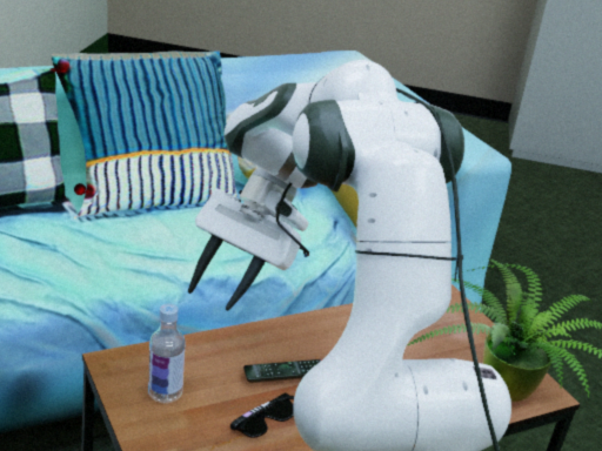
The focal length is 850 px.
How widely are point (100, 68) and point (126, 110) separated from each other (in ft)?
0.460

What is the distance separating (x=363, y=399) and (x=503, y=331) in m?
0.741

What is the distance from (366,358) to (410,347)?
924 millimetres

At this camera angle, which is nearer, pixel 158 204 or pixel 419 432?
pixel 419 432

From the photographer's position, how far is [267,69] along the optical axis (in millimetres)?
2672

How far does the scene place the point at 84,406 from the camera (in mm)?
1758

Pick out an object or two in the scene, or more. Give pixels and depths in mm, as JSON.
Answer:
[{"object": "bottle", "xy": [172, 359], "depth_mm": 1552}, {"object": "green potted fern", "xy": [513, 342], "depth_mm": 1638}, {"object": "black sunglasses", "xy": [245, 424], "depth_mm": 1573}, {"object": "dark grey remote control", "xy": [268, 368], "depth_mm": 1703}, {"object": "striped pillow", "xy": [139, 125], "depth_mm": 2235}]

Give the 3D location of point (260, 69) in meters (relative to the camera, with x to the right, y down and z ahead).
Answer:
(-0.126, -0.486, 2.666)

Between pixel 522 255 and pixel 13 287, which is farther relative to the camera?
pixel 522 255

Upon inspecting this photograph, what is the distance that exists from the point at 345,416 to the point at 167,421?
2.348ft

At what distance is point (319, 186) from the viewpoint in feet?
8.345

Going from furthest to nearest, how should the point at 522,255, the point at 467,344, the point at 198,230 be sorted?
the point at 522,255, the point at 198,230, the point at 467,344

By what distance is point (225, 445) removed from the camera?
1528 mm

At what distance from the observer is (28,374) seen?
6.321 feet

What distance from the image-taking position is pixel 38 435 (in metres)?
2.126

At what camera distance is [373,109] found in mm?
1037

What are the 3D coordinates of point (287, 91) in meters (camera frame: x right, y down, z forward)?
(-0.020, -0.197, 1.251)

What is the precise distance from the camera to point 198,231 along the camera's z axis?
223.0 cm
